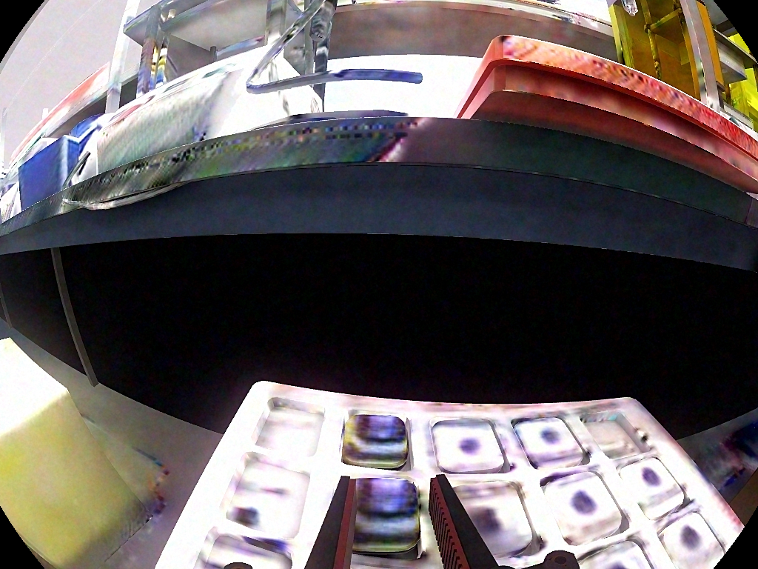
Operator: how far left right up down to get on the spot at pixel <292, 121>
Use cm. Just the number. Use signs: + is left and up.
Robot: (7.5, 24.2)
Operator: Using the camera on the wrist, should the hand be nudged up or down to point right at the hose?
Robot: up
Operator: Would you say the small rounded squares is less than 8 cm from the gripper's fingertips?
Robot: yes
Operator: How far should you strafe to line up with the hose in cm? Just the number. Positive means left.
Robot: 1.7
Operator: Is the hose still farther away than 6 cm along the line the tool tip is pointing?
Robot: no
Operator: In image terms, is the spot at pixel <352, 397> left of the end effector?
Robot: yes
